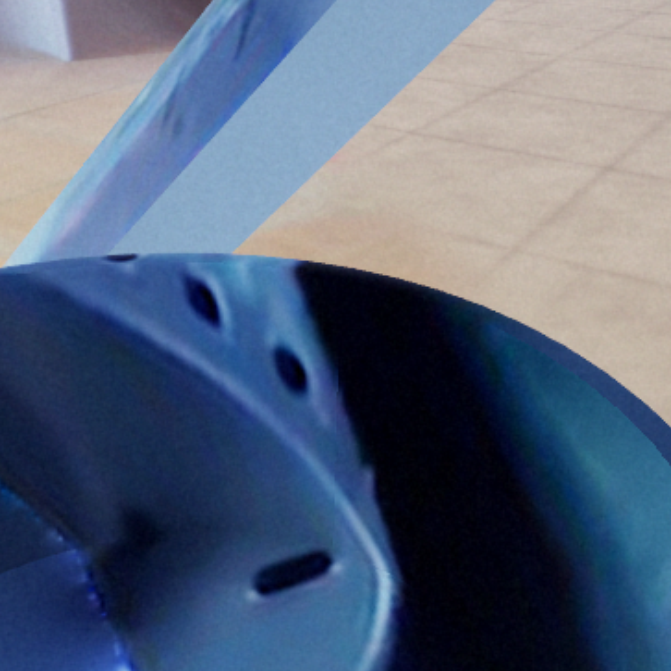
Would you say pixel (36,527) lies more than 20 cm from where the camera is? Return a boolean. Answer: true
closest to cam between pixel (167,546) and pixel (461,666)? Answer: pixel (461,666)
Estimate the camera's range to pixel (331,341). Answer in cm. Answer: approximately 29.3 cm
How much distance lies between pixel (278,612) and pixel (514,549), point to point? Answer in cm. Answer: approximately 9.1 cm
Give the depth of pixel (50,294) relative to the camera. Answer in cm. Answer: approximately 29.6 cm
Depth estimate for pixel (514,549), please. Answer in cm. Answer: approximately 26.1 cm
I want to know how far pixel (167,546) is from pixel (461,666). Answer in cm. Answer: approximately 12.3 cm
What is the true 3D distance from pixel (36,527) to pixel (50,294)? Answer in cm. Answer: approximately 9.2 cm
